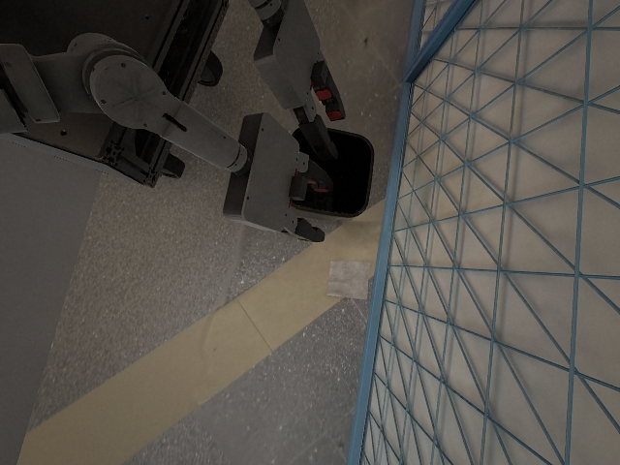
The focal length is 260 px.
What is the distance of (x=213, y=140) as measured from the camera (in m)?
0.318

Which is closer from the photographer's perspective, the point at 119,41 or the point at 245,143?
the point at 245,143

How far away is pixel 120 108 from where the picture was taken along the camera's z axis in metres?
0.248

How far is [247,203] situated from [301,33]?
34.4cm

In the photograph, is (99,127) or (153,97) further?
(99,127)

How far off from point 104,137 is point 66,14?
0.220 m

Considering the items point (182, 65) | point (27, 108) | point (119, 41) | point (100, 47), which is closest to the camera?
point (27, 108)

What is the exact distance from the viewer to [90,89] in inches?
9.72

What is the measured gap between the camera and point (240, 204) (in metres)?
0.381

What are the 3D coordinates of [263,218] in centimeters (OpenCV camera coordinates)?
(-7.7, -2.3, 41.8)

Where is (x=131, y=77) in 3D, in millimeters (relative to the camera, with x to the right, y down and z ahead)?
(-168, -146, 240)

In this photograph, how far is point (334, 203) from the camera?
867 mm

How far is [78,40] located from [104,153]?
193 mm

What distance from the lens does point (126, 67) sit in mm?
234

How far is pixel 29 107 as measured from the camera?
22.0 cm

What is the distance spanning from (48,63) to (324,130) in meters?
0.442

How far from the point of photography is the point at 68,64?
23.4 centimetres
